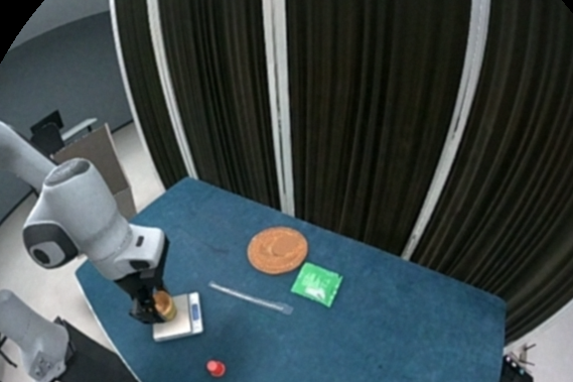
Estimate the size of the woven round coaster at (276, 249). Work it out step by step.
Physical size ≈ 15.6 cm
Edges: (247, 250), (308, 250)
Size in the image = 308 - 247 = 61 px
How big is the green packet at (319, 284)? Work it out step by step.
Physical size ≈ 9.7 cm
Edges: (298, 275), (336, 291)
Size in the image = √((336 - 298)² + (291 - 275)²) = 41 px
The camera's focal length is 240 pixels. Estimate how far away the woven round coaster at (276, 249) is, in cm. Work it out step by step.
Depth = focal length × physical size / size in the image = 240 × 15.6 / 61 = 61.4 cm
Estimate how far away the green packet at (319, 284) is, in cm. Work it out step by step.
Depth = focal length × physical size / size in the image = 240 × 9.7 / 41 = 56.8 cm
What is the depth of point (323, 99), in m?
0.522
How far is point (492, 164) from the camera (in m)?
0.416
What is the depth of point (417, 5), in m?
0.303
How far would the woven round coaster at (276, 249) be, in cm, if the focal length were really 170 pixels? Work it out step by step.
Depth = focal length × physical size / size in the image = 170 × 15.6 / 61 = 43.5 cm
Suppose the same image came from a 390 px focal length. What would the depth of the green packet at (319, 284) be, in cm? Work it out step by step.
Depth = focal length × physical size / size in the image = 390 × 9.7 / 41 = 92.3 cm
